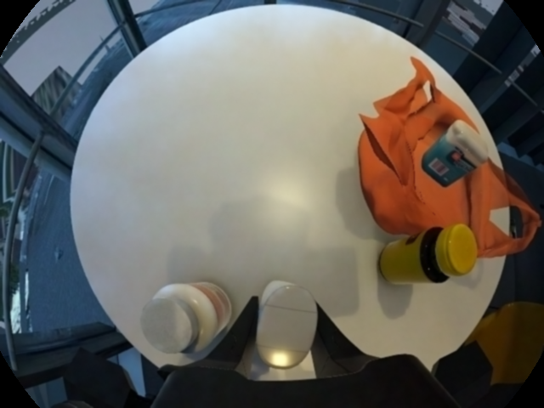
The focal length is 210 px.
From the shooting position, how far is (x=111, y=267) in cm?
20.6

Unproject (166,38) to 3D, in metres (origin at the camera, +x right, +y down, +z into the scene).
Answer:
(-0.269, -0.420, 0.379)

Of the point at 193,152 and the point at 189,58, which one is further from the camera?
the point at 189,58

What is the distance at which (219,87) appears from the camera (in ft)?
0.99

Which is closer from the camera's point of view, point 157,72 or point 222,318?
point 222,318

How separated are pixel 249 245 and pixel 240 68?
299mm

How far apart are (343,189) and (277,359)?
0.664 ft

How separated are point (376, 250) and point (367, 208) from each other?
0.05m

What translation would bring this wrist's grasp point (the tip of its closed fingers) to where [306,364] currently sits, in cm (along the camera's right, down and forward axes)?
(3.1, 10.5, 4.8)

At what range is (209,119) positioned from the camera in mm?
277

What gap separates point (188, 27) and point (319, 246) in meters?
0.60

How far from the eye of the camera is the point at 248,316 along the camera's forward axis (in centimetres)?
10.6

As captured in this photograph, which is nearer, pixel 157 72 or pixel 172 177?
pixel 172 177

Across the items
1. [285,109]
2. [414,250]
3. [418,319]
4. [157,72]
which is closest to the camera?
[414,250]

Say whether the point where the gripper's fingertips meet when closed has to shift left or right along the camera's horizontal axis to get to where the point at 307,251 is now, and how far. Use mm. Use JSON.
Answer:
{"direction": "right", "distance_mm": 32}

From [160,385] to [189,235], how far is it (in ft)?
5.05

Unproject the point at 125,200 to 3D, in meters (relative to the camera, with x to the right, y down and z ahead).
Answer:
(-0.194, -0.005, 0.235)

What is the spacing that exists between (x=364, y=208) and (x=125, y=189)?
308 millimetres

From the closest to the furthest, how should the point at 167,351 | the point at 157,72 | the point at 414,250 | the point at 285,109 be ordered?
the point at 167,351, the point at 414,250, the point at 285,109, the point at 157,72

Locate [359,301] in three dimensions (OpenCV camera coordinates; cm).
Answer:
(9.5, 10.6, 20.1)

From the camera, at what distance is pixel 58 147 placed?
0.57 meters

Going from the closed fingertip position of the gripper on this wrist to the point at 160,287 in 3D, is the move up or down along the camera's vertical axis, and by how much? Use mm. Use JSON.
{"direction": "down", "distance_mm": 29}

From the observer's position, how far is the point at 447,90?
33.8cm

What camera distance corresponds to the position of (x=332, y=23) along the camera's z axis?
40.5 centimetres

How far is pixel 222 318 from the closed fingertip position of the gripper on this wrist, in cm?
6.0

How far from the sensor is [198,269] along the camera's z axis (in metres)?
0.21

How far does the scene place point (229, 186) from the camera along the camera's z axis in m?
0.24
